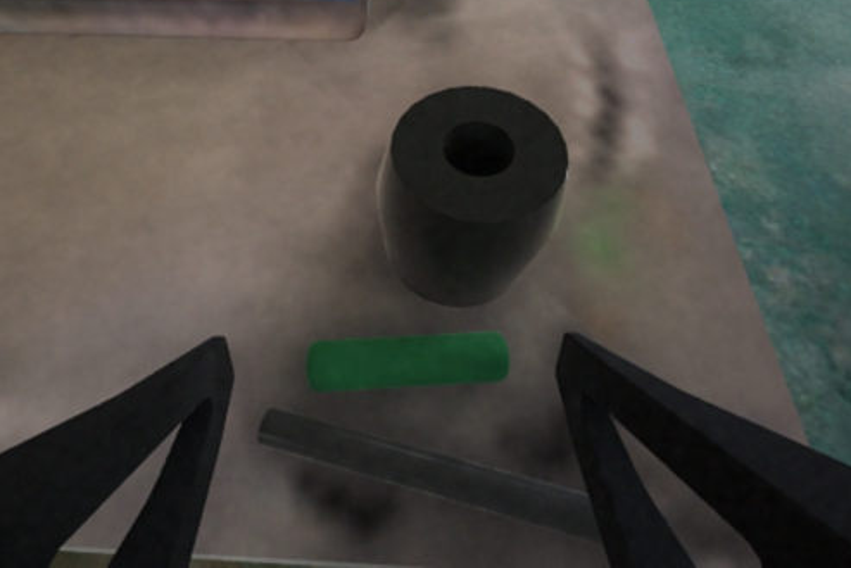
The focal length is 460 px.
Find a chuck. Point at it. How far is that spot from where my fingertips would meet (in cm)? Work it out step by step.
Where the fingertips would meet: at (394, 353), depth ≈ 11.6 cm
Chuck: at (499, 168), depth ≈ 12.5 cm
Ahead = object depth − fingertip depth = 12.5 − 11.6 = 0.9 cm
Right of the fingertips ≈ 2.9 cm
Down from the fingertips ≈ -4.9 cm
Total distance = √(ahead² + right² + down²) = √(0.9² + 2.9² + (-4.9)²) = 5.8 cm
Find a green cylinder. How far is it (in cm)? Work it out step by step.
Position in the image: (446, 363)
Edge pixels: (305, 367), (509, 355)
Apparent size = √((509 − 305)² + (367 − 355)²) = 204 px
Physical size ≈ 5.4 cm
Distance from the camera = focal length × physical size / apparent size = 460 × 5.4 / 204 = 12.2 cm
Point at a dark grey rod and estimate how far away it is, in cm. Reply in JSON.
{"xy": [548, 508], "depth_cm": 10.9}
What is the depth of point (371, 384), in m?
0.122
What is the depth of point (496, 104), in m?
0.121
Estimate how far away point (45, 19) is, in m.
0.200
